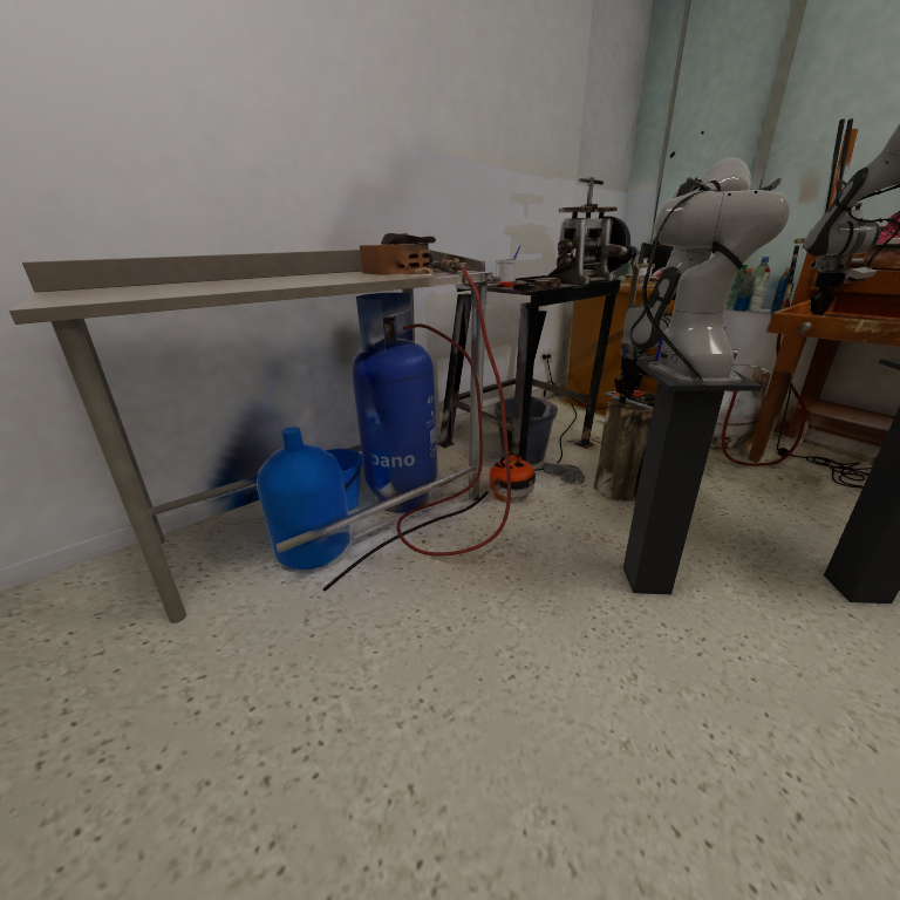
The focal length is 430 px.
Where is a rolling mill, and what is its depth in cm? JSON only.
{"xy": [602, 251], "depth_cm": 189.2}
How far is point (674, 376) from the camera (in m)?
1.020
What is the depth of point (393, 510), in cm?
175.6
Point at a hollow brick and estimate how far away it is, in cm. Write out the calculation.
Pixel: (373, 264)
Opposite edges: (361, 260), (428, 258)
Apparent size = sqrt((428 - 361)^2 + (260 - 258)^2) = 67 px
Real size: about 23.4 cm
Distance = focal length * real size / apparent size = 430 * 23.4 / 67 = 150.2 cm
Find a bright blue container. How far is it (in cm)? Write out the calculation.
Pixel: (294, 499)
Opposite edges: (286, 427), (321, 567)
Apparent size = sqrt((321 - 286)^2 + (567 - 427)^2) = 144 px
Real size: about 47.6 cm
Distance = focal length * real size / apparent size = 430 * 47.6 / 144 = 142.1 cm
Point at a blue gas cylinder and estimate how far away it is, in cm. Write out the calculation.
Pixel: (380, 384)
Opposite edges: (355, 400), (434, 391)
Apparent size = sqrt((434 - 355)^2 + (400 - 391)^2) = 80 px
Real size: about 29.1 cm
Distance = focal length * real size / apparent size = 430 * 29.1 / 80 = 156.4 cm
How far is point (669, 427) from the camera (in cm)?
109.0
